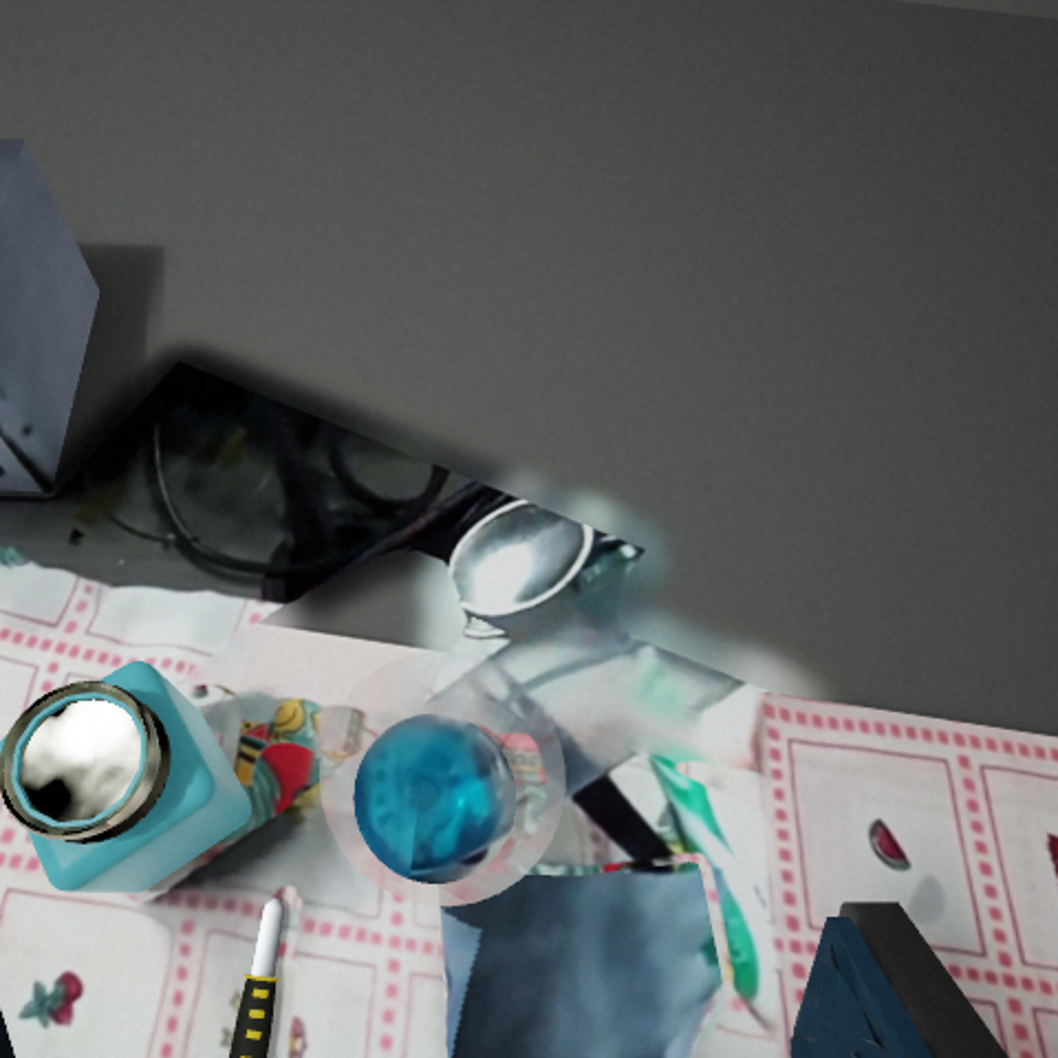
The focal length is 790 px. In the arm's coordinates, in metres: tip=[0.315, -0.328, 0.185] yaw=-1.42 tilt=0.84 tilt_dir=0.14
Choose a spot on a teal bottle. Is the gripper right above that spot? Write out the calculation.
Teal bottle: pixel (192, 779)
Where the gripper would land: (399, 926)
Error right in the picture ~ -0.063 m
Error up in the picture ~ 0.041 m
Picture right, in the arm's axes = (cos(yaw), sin(yaw)) = (cos(-1.42), sin(-1.42)) = (0.150, -0.989)
Picture up, in the arm's axes = (-sin(yaw), cos(yaw)) = (0.989, 0.150)
Move = error right * picture right + error up * picture up = -0.063 * (0.150, -0.989) + 0.041 * (0.989, 0.150) = (0.031, 0.068) m
Goal = tip + move = (0.315, -0.328) + (0.031, 0.068) = (0.346, -0.260) m
Length of the move = sqrt(0.031**2 + 0.068**2) = 0.075 m
Lined up (within 0.02 m)? 0.075 >= 0.02, so no
